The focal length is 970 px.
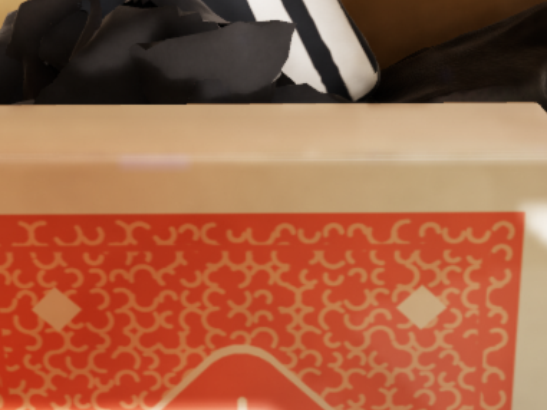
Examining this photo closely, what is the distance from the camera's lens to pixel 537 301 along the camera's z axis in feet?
0.313

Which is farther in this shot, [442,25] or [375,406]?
[442,25]

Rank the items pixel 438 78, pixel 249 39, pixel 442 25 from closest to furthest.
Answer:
pixel 249 39, pixel 438 78, pixel 442 25

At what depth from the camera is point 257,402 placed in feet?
0.328

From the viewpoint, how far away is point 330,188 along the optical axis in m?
0.092

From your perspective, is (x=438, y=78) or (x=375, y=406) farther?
(x=438, y=78)

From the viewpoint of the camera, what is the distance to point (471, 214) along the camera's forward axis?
0.303 feet

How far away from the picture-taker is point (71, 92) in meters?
0.293

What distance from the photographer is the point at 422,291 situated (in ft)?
0.313

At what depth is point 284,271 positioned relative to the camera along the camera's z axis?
95 millimetres

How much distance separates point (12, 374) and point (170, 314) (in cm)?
1.8

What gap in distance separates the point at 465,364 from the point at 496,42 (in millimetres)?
279

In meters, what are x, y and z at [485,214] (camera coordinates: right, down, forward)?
(0.020, 0.001, 0.092)

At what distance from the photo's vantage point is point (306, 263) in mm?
95

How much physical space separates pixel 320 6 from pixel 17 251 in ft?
0.869

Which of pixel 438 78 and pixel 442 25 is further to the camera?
pixel 442 25

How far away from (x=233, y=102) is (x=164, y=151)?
0.192 meters

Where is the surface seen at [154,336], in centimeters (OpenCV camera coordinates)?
(-1.2, 1.3, 9.8)

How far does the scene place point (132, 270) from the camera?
0.095 meters

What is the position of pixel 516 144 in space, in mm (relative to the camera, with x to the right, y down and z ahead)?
(23, -6, 93)

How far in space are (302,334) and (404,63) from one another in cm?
29.2

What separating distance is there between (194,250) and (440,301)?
0.081 ft

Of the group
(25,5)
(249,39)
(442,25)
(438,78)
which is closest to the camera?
(249,39)
